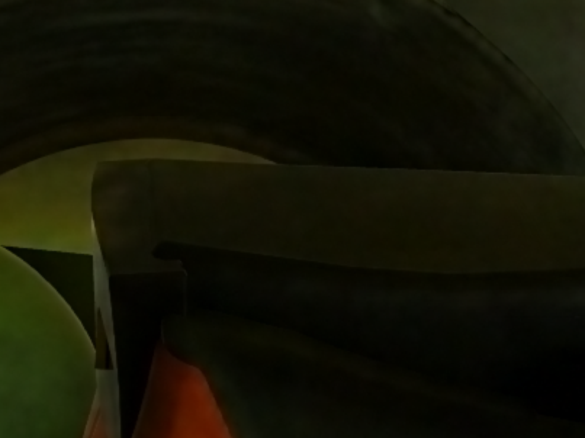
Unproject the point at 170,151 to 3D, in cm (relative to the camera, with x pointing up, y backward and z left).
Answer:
(1.0, -24.6, 1.8)

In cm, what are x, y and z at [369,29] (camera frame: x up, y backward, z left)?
(2.2, -19.6, -0.9)

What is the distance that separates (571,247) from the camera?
14.0 cm

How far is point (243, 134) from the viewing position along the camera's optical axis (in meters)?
0.20

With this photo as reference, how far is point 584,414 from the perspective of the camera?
13.3 cm

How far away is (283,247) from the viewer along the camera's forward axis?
0.446 ft

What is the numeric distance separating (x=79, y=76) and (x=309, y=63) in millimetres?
27

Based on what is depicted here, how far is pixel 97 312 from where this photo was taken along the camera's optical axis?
0.14m

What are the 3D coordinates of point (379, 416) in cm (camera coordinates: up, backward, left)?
(-1.5, -12.8, -0.7)

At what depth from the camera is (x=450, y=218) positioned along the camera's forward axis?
0.15 m

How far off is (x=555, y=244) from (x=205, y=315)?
0.03 m

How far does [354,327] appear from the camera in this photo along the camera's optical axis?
13.3 centimetres

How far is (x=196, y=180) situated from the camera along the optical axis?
15.1 centimetres

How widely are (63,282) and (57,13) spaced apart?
13.3 cm

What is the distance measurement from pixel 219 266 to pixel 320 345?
0.01 m

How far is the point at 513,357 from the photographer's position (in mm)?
135
